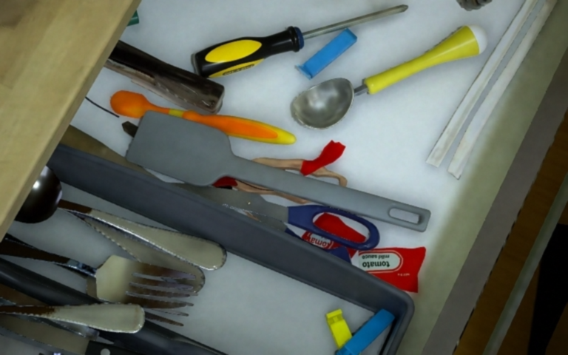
<question>Looking at this photo, what's the depth of the yellow ice cream scoop seen at (x=333, y=104)? Tell me briefly.</question>
<answer>Roughly 5.4 ft from the viewpoint.</answer>
<question>How far does the fork seen at (x=114, y=272) sit from the off-white thin strip seen at (x=473, y=126)? Answer in a sentence.</question>
<answer>They're about 1.1 ft apart.</answer>
<question>How much distance separates the camera from the grey spatula seen at (x=168, y=156)? Tell me briefly.</question>
<answer>About 5.3 ft from the camera.</answer>
<question>For this image, determine the depth of the metal cutlery seen at (x=100, y=318). Tell me briefly.</question>
<answer>5.1 ft.</answer>
<question>Check whether the distance from the camera to the fork seen at (x=114, y=272) is below 8.8 ft.</question>
<answer>yes</answer>
<question>Camera distance of the off-white thin strip seen at (x=473, y=126)? Tell me briefly.</question>
<answer>5.4 ft from the camera.</answer>
<question>depth from camera for the spot at pixel (x=467, y=332)
Tell me briefly.</question>
<answer>About 7.6 ft from the camera.</answer>
<question>Compute the depth of the utensil seen at (x=305, y=165) in camera coordinates. Tell me briefly.</question>
<answer>About 5.3 ft from the camera.</answer>
